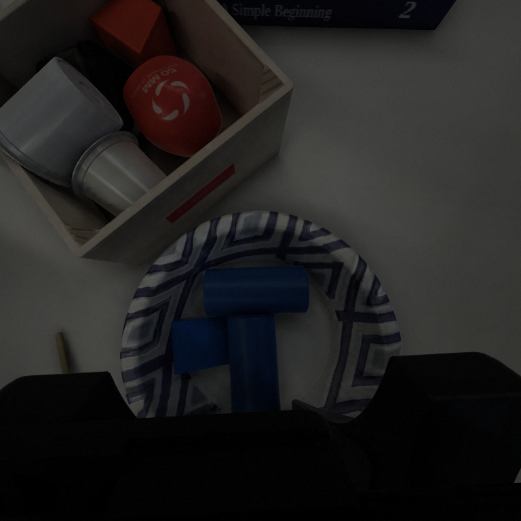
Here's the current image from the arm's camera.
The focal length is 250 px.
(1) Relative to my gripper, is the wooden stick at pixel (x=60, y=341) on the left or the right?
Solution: Left.
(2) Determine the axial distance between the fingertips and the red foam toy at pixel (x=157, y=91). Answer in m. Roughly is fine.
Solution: That'd be 0.05 meters.
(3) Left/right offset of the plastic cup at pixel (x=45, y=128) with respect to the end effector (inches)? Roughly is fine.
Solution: About 4 inches to the left.
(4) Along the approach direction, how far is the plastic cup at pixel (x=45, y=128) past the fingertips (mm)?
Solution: Roughly 24 millimeters.
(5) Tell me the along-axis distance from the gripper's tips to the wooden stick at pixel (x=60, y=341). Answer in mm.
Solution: The wooden stick at pixel (x=60, y=341): 34 millimeters.
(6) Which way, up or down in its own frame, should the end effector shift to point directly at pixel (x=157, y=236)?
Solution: Shift up.
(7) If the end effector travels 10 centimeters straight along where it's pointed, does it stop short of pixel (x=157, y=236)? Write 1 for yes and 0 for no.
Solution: 0
